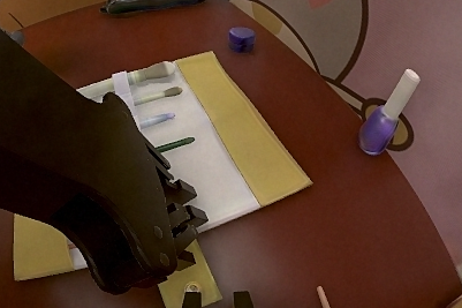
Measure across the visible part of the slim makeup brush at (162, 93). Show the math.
True size: about 4.6 cm
Edge pixels: (133, 101), (181, 89)
Size in the image = sqrt((181 - 133)^2 + (101 - 89)^2) = 49 px
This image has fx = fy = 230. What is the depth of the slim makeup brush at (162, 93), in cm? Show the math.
Distance = focal length * true size / size in the image = 230 * 4.6 / 49 = 21.6 cm
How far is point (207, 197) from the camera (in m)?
0.15
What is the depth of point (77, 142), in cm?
6.1
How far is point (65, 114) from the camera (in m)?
0.06
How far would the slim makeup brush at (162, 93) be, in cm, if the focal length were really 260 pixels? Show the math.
Distance = focal length * true size / size in the image = 260 * 4.6 / 49 = 24.4 cm
